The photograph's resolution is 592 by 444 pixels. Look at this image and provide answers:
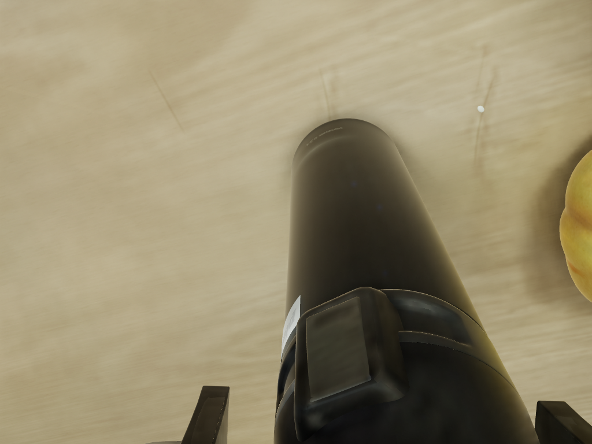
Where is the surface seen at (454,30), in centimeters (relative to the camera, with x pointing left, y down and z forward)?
(-8.4, -10.1, 27.7)

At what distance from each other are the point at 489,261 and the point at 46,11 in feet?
0.974

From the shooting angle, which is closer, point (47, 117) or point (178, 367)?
point (47, 117)

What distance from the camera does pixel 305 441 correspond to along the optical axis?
0.366 ft

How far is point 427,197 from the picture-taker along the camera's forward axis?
0.319 meters

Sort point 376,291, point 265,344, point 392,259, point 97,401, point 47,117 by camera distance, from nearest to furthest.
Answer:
point 376,291 → point 392,259 → point 47,117 → point 265,344 → point 97,401

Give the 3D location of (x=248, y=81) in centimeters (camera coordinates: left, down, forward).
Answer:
(2.6, -7.8, 29.0)

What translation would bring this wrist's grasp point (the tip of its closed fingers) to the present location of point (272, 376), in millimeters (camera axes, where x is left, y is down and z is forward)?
(42, 58, 223)

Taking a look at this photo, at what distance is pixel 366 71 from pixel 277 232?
0.112 meters

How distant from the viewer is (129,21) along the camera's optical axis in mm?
278

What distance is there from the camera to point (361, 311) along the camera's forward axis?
126mm

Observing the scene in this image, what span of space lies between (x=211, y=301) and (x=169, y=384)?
84 mm

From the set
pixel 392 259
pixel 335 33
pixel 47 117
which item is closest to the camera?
pixel 392 259

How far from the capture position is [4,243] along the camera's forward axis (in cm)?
33.9

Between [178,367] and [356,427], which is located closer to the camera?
[356,427]

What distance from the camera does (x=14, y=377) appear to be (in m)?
0.389

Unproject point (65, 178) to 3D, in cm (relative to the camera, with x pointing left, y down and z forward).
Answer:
(14.0, -2.7, 31.8)

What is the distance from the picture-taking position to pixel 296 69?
0.942 ft

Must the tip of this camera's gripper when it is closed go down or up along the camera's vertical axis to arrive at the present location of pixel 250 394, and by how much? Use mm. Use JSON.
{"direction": "down", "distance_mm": 74}

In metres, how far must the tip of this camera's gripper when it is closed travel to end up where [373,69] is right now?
0.188

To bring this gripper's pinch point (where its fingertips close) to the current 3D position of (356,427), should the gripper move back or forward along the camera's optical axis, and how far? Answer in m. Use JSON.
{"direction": "back", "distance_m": 0.056}

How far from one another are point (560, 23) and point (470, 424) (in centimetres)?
24.7

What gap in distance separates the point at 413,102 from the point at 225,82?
105 millimetres

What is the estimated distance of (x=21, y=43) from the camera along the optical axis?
0.931 feet

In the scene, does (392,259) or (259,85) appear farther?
(259,85)

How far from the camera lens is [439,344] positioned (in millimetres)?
120

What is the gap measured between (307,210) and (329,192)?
0.012m
